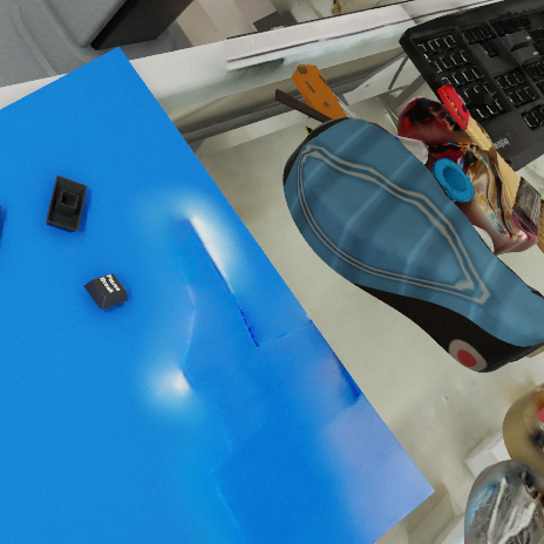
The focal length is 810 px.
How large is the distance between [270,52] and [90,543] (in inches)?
15.75

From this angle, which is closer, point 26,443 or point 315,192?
point 26,443

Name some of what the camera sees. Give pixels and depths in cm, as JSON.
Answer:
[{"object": "clear oval container", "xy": [512, 504], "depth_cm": 52.0}, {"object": "black pause keycap", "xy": [110, 289], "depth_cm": 42.7}, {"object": "paint brush", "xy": [532, 204], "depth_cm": 70.5}]

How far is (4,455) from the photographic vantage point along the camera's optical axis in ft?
1.201

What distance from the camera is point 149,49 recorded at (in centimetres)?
145.6

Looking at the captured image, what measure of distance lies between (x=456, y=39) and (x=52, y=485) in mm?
588

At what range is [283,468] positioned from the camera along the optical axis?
17.66 inches

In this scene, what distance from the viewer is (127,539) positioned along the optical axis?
1.249 feet

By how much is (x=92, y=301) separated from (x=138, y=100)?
15.5 centimetres

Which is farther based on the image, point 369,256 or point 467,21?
point 467,21

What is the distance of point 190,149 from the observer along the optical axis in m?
0.522

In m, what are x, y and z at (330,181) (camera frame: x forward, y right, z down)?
(0.533, 0.038, -0.060)

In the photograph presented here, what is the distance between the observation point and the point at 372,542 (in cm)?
46.0

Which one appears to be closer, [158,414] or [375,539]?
[158,414]

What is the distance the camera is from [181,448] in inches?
16.48

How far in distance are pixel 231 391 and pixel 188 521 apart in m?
0.078

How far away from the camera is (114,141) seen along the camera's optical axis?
0.488m

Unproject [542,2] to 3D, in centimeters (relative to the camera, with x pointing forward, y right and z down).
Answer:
(92.7, 31.1, -31.0)
